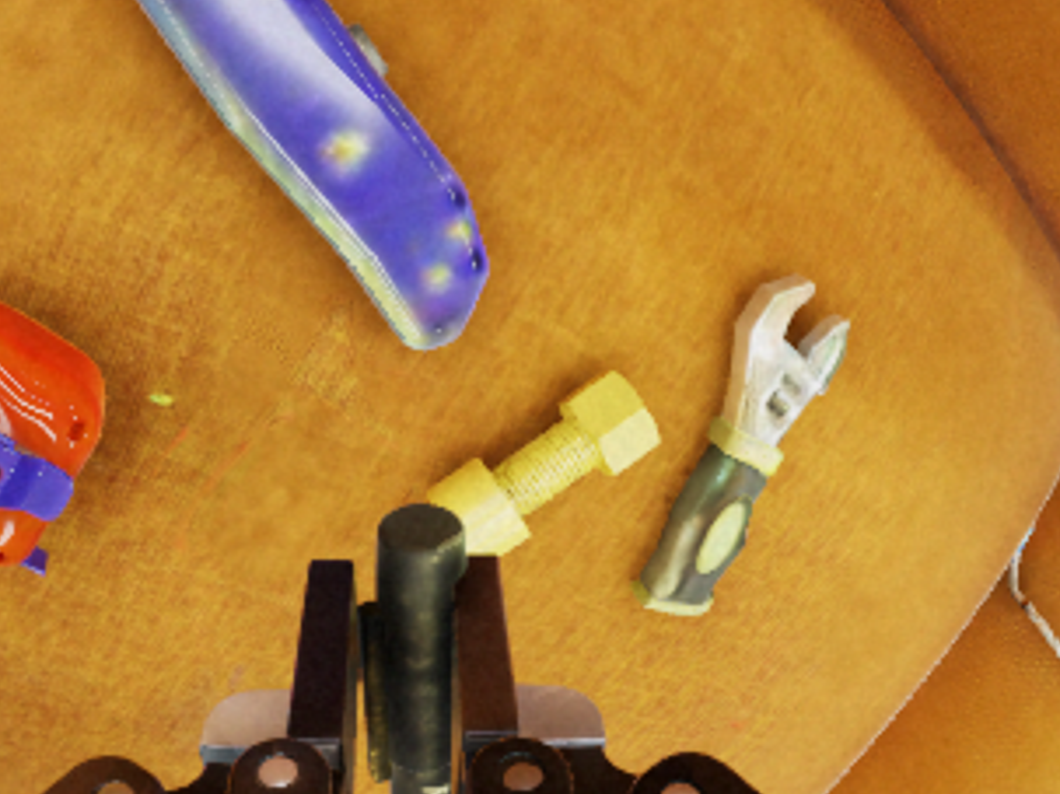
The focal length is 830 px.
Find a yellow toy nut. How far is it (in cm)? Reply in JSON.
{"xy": [610, 421], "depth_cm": 23.0}
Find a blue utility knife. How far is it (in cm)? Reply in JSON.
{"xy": [285, 85], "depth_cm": 17.1}
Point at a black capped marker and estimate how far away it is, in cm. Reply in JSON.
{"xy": [404, 669], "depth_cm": 12.8}
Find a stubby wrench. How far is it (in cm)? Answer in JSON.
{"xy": [715, 494], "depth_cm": 26.5}
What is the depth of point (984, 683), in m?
0.413
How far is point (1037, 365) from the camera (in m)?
0.334
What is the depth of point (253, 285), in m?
0.208
